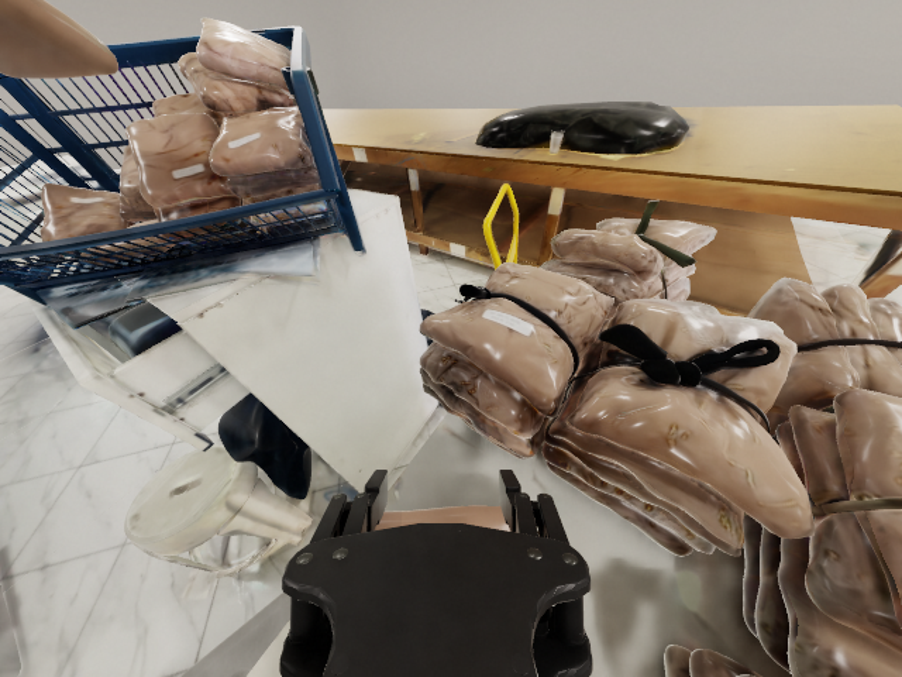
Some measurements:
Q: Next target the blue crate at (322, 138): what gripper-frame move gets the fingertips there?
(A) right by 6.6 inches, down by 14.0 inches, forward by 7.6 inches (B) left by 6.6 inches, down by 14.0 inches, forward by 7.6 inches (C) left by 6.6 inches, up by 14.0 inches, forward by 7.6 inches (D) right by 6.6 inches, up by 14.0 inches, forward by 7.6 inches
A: C
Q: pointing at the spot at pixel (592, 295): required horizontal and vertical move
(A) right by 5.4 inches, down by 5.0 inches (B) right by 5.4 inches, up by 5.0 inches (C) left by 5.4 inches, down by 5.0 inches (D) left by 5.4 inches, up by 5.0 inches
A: B
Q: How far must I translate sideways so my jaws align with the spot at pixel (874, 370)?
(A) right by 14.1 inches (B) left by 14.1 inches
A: A
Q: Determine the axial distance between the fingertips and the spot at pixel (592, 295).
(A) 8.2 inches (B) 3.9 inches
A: B
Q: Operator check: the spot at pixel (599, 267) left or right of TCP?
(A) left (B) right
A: B
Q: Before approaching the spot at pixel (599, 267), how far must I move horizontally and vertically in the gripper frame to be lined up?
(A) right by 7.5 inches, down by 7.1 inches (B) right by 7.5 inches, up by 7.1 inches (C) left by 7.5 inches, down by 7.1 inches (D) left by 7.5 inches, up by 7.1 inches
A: B
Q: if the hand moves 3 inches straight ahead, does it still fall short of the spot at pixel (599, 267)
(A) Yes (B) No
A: A
